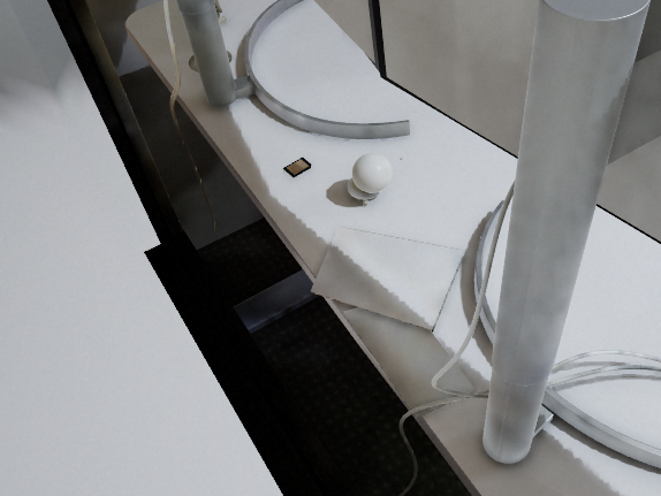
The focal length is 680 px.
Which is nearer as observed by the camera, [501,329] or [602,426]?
[501,329]

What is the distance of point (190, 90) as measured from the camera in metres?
1.04

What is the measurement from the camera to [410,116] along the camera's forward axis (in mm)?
941

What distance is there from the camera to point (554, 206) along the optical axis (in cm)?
35.6

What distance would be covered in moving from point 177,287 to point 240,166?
0.99 metres

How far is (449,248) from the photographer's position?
77.3 cm

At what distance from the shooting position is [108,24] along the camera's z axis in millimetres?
1398

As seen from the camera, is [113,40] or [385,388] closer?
[113,40]

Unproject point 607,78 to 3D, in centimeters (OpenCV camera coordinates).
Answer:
(12.3, -7.5, 29.7)

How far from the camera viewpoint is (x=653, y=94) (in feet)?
1.09

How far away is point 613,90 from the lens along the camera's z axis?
304 mm

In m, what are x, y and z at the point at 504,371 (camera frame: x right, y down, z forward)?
(0.129, 0.091, 0.490)

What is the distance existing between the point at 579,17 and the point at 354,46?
2.697 ft

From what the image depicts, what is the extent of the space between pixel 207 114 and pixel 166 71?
0.14 m

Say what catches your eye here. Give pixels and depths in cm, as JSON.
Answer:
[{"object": "flat white square sheet", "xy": [408, 271], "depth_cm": 75.6}, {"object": "monitor", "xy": [350, 2], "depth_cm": 67.2}]

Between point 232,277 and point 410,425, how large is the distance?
64.4cm

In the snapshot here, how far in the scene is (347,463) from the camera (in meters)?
1.45

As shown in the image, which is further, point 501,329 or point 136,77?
point 136,77
